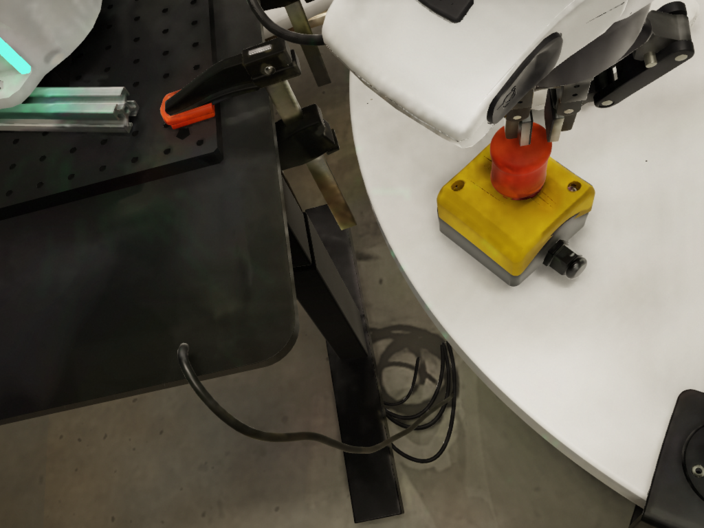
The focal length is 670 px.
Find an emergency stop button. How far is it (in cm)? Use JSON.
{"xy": [516, 229], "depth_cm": 43.1}
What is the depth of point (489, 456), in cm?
110.9
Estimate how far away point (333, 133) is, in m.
0.565
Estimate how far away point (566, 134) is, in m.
0.529
